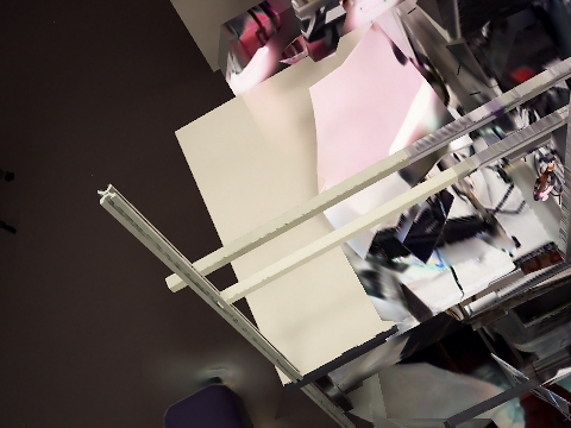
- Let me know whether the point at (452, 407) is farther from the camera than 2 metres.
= Yes
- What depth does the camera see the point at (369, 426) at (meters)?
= 2.58
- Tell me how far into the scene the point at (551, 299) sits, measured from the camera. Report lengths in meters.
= 2.37
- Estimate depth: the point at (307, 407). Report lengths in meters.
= 2.69
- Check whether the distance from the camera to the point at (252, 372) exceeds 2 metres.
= Yes
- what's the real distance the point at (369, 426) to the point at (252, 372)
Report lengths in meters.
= 0.53
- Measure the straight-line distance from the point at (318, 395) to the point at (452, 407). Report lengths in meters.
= 0.65
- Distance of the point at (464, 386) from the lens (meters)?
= 2.55
